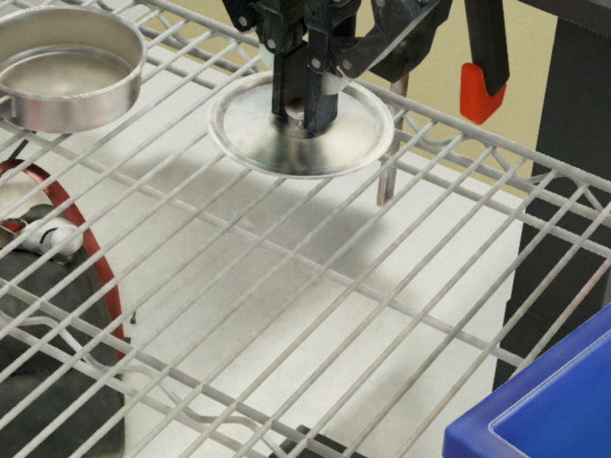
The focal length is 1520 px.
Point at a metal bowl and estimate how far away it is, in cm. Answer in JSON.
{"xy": [105, 53], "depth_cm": 91.3}
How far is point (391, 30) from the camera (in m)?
0.72
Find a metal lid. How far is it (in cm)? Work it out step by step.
Location: (275, 140)
Edge pixels: (205, 115), (392, 139)
Size in pixels = sqrt((392 - 205)**2 + (139 - 115)**2) = 189 px
Actual size ~ 9.9 cm
Depth = focal length * actual size / size in pixels = 1520 * 9.9 / 189 = 79.6 cm
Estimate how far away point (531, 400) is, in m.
0.54
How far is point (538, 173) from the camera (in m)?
1.15
